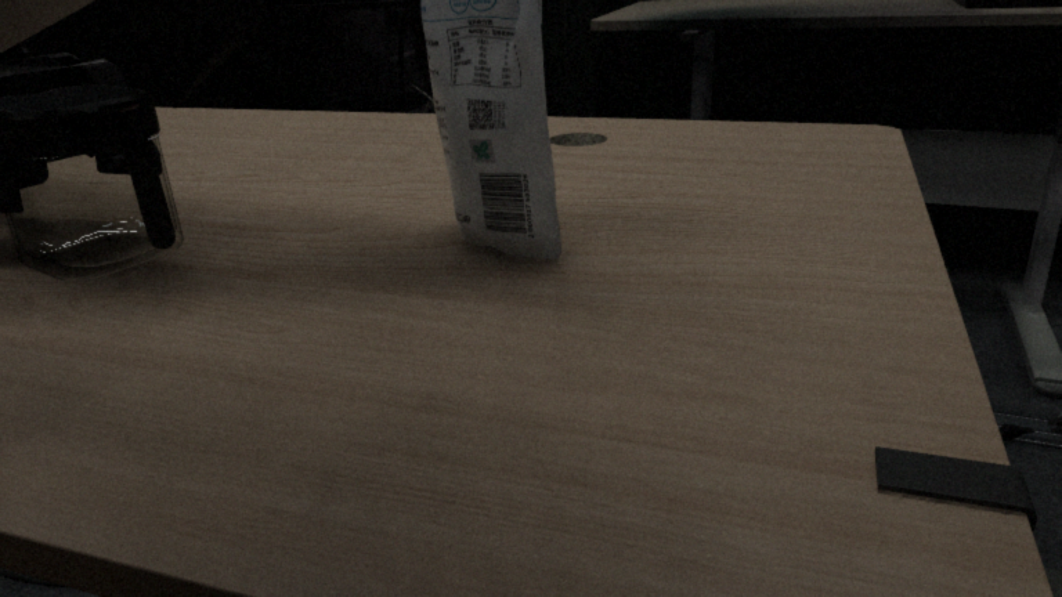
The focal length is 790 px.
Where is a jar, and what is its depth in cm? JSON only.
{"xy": [107, 212], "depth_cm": 41.0}
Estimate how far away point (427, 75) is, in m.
2.035
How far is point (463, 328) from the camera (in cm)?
34.4
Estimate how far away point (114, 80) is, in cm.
47.0
